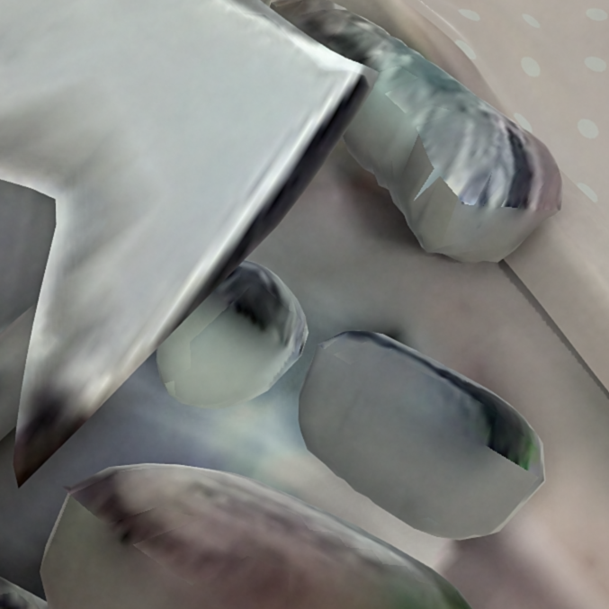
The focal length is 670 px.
Quick one: point (388, 474) or point (153, 111), which is farther out from the camera?
a. point (153, 111) b. point (388, 474)
Answer: b
How far into the scene is point (448, 592), counting from the camera?
a. 6.1 centimetres b. 12.2 centimetres
Answer: b
What depth does the camera see point (254, 353) at?
a. 26.5 centimetres b. 14.6 centimetres c. 8.1 centimetres
Answer: b
